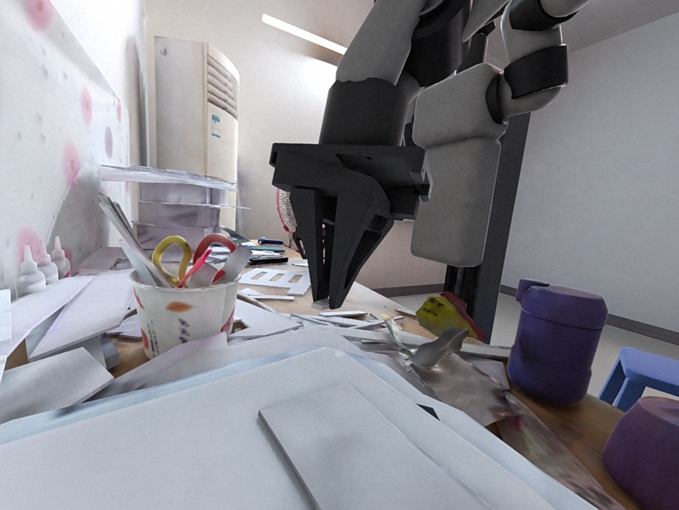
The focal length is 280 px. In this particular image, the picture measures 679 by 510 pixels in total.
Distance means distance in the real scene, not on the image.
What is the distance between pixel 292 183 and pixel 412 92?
0.11 m

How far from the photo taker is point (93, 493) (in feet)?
0.33

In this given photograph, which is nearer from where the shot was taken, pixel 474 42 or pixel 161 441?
pixel 161 441

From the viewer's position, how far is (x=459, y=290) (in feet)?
2.42

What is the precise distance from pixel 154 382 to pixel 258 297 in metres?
0.34

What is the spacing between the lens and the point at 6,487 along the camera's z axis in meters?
0.10

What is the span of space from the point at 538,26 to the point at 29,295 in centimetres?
85.2

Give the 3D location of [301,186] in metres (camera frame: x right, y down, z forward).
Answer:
(-0.024, -0.043, 0.171)

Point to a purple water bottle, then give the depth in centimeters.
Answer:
(555, 378), 28.3 centimeters

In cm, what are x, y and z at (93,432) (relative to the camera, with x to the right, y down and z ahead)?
(-11.2, 8.1, 12.6)

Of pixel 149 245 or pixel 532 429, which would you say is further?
pixel 149 245

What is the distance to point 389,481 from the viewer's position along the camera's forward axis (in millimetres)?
122

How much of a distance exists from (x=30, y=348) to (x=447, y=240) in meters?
0.66

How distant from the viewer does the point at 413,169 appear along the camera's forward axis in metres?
0.15

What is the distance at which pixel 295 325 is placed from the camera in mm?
393

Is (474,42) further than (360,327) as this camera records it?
Yes

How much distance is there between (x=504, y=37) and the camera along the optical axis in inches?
19.92

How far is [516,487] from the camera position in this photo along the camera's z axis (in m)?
0.13
